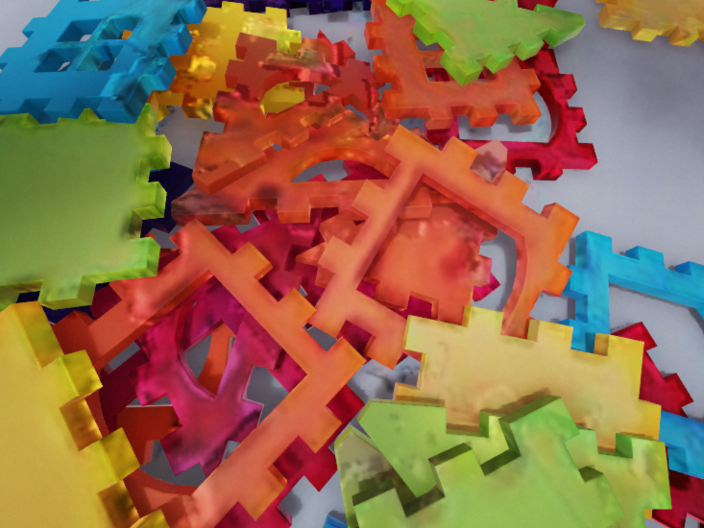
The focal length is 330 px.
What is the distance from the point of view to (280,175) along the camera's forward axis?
0.260 ft

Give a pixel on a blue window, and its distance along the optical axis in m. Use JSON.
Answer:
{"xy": [47, 40], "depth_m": 0.091}

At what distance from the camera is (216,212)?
0.238 feet

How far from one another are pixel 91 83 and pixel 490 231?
0.105 m

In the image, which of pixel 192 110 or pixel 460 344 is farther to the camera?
pixel 192 110

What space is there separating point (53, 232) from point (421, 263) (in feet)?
0.250

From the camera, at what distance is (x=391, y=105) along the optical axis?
92mm

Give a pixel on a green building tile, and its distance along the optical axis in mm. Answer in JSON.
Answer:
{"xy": [425, 427], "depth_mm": 58}

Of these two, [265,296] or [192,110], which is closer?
[265,296]

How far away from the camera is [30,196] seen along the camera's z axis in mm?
69

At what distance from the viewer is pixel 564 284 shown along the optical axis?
0.075 metres

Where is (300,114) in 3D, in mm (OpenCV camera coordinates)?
(-14, -39, 87)

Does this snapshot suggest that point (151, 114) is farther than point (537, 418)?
Yes

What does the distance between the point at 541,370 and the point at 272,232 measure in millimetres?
64

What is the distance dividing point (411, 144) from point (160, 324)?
0.211 feet

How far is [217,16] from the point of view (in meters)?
0.105

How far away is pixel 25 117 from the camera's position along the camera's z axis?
0.079 meters

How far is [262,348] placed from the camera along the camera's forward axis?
0.069m

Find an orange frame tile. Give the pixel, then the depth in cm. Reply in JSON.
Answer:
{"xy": [230, 479], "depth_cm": 5.7}

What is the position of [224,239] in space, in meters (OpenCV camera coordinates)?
(-0.029, -0.006, 0.075)
